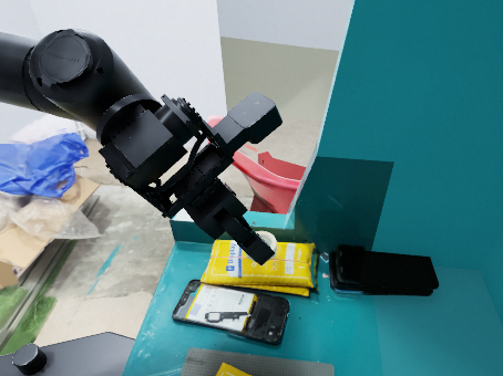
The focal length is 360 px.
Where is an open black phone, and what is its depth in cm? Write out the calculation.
Pixel: (266, 316)
Opposite edges: (180, 298), (285, 321)
Size in pixels = sqrt((285 - 180)^2 + (321 - 298)^2) = 107 px
Physical size ≈ 16.3 cm
Distance = focal length * physical size / size in pixels = 360 * 16.3 / 107 = 54.8 cm
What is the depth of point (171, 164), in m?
0.376
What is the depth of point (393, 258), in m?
0.594
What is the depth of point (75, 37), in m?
0.329
